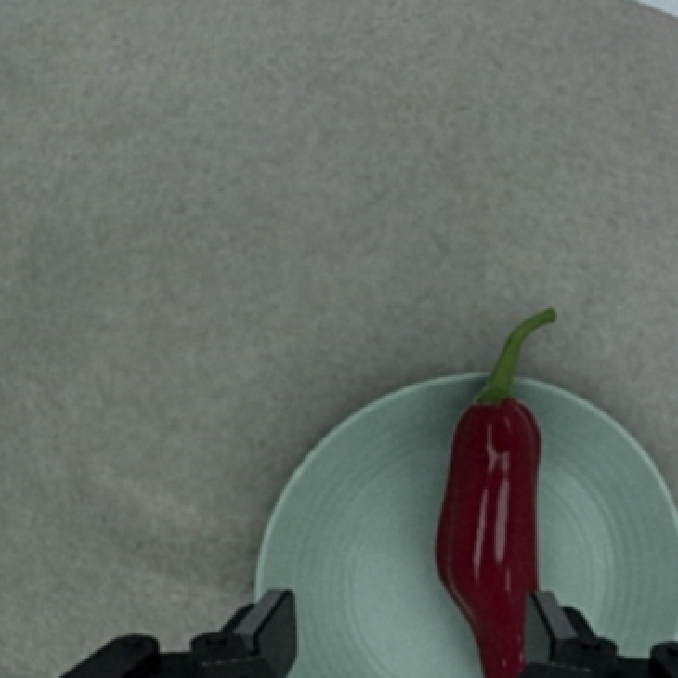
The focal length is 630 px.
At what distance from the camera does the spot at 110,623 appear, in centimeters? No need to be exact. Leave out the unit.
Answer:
27
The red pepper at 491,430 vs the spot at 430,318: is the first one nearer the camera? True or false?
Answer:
true
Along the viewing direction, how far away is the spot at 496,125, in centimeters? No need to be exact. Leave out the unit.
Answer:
31
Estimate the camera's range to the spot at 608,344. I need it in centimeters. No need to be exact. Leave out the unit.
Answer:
29
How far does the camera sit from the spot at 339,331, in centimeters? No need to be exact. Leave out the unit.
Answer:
29
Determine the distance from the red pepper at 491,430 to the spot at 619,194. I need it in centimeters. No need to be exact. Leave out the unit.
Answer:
16
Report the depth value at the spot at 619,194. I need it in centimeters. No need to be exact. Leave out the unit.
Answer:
30
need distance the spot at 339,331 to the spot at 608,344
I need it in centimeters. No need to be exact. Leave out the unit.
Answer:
13
